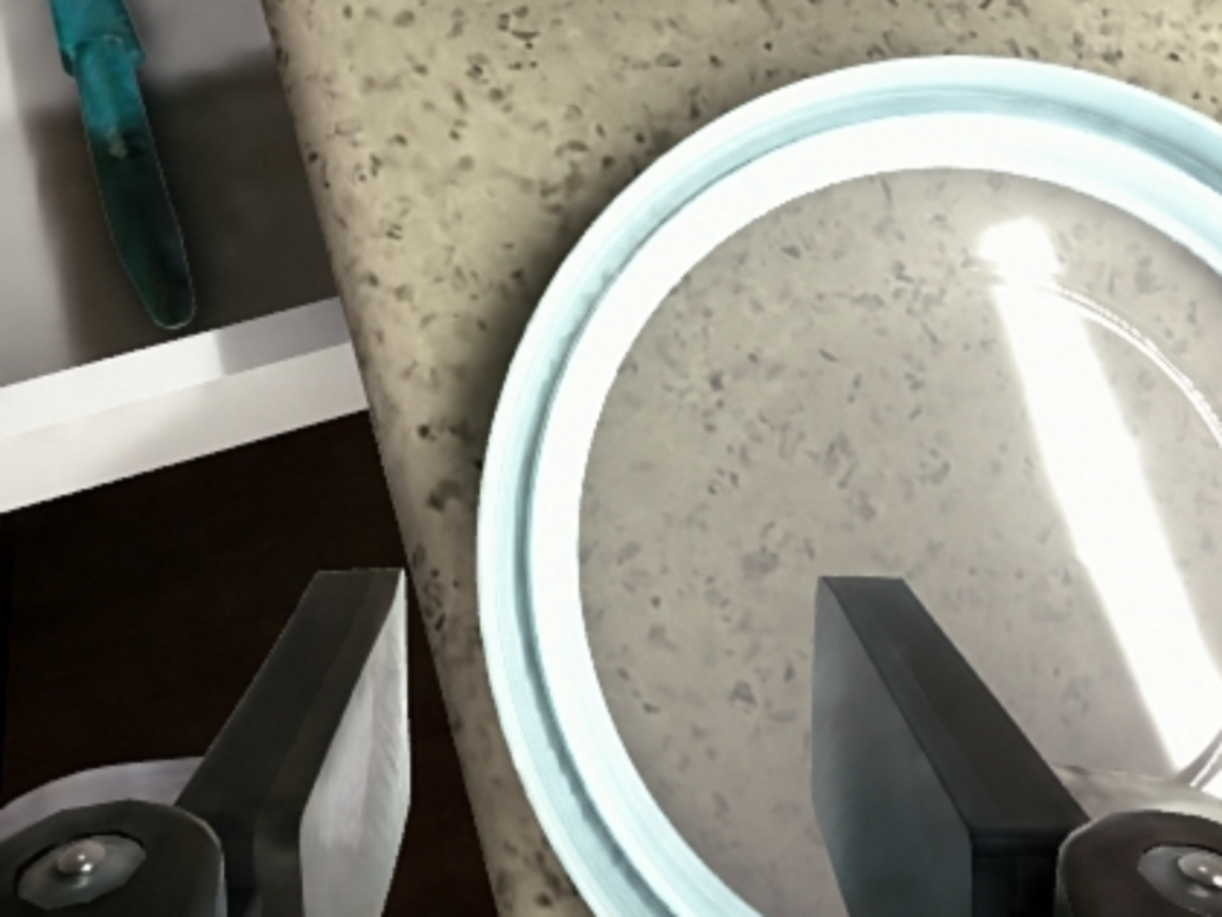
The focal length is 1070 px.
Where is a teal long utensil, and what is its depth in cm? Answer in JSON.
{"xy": [138, 219], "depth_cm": 33.1}
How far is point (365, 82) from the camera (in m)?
0.221
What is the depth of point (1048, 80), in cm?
21.3
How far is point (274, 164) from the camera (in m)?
0.353
